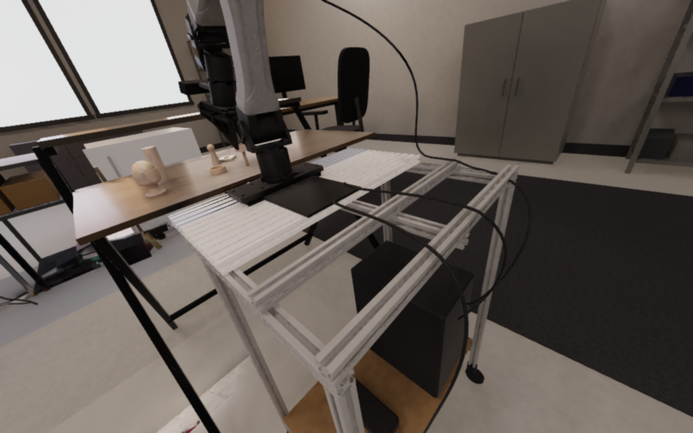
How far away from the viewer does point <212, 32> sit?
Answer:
51.9 centimeters
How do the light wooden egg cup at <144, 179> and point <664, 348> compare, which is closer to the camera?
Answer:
The light wooden egg cup at <144, 179>
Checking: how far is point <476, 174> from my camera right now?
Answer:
52.0 centimeters
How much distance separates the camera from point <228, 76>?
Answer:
57.0 centimeters
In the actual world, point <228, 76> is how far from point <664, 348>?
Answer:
152.5 centimeters
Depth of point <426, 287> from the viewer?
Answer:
55.2 centimeters
